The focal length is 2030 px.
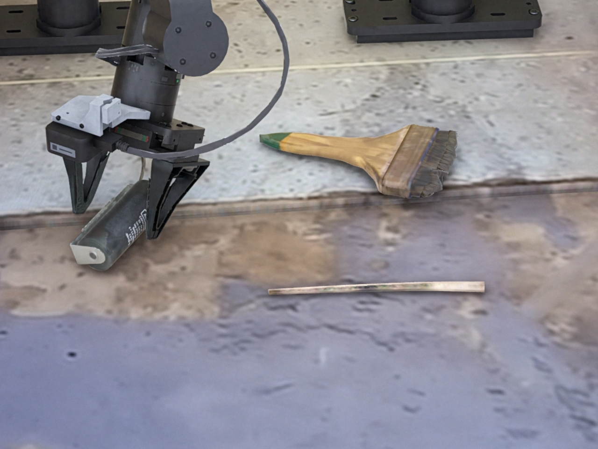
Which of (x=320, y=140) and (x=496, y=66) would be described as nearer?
(x=320, y=140)

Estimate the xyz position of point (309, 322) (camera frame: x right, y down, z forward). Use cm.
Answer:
(0.9, 8.1, 169.4)

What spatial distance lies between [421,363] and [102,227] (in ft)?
1.004

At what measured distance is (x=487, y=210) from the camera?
182.7 cm

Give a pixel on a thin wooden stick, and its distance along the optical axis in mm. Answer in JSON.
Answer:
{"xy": [420, 287], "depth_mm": 1723}

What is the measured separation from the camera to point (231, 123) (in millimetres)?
1937

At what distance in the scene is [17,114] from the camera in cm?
195.2

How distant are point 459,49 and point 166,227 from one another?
41.1cm

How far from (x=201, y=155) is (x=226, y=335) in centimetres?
26.4

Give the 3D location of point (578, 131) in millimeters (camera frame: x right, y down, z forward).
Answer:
(264, -88, 1923)

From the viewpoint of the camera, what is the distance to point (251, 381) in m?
1.629

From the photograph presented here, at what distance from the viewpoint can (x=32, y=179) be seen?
186.0 cm

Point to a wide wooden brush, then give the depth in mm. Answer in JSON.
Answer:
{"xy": [416, 148], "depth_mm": 1863}

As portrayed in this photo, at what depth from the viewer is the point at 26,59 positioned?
6.685 feet

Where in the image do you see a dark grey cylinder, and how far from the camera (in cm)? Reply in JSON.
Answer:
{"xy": [130, 213], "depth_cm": 176.2}

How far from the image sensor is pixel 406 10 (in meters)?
2.072

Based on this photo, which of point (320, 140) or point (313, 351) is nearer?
point (313, 351)

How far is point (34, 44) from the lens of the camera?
2.034 m

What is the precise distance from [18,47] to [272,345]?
0.531 m

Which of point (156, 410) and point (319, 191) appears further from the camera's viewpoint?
point (319, 191)
